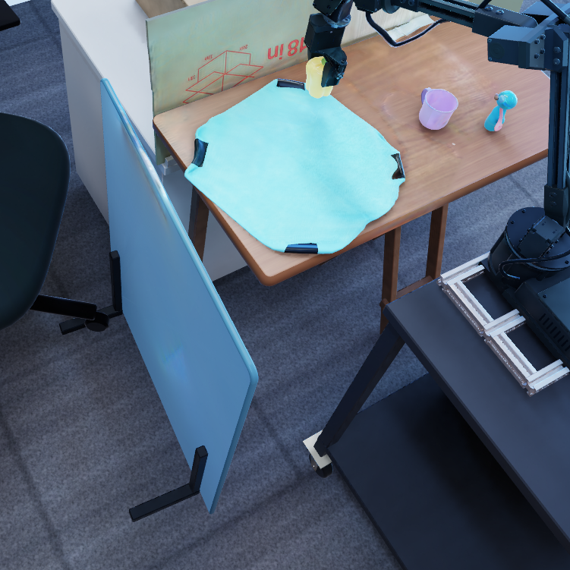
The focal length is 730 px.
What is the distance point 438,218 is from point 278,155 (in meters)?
0.627

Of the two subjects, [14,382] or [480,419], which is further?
[14,382]

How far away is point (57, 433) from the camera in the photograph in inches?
60.24

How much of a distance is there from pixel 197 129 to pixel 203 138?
1.7 cm

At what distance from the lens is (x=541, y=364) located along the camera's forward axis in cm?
101.9

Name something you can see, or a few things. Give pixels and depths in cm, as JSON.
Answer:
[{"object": "turquoise cloth", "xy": [275, 138], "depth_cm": 112.2}, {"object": "purple cup", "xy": [436, 114], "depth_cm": 114.9}]

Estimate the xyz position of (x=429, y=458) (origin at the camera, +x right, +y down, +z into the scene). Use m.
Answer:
(0.279, 0.339, 1.490)

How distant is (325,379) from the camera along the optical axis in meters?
1.703

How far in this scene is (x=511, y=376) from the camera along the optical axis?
3.289 ft

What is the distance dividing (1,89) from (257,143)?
47.92 inches

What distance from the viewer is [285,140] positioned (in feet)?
3.686

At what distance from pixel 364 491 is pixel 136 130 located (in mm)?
802

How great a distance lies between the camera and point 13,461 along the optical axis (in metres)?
1.485

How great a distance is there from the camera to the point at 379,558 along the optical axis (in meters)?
1.523

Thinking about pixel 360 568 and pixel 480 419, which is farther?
pixel 360 568

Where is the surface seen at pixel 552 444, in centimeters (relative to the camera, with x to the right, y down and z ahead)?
(33.1, 19.7, 96.2)

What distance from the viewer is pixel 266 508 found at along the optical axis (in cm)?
153.1

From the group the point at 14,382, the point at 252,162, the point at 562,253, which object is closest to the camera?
the point at 562,253
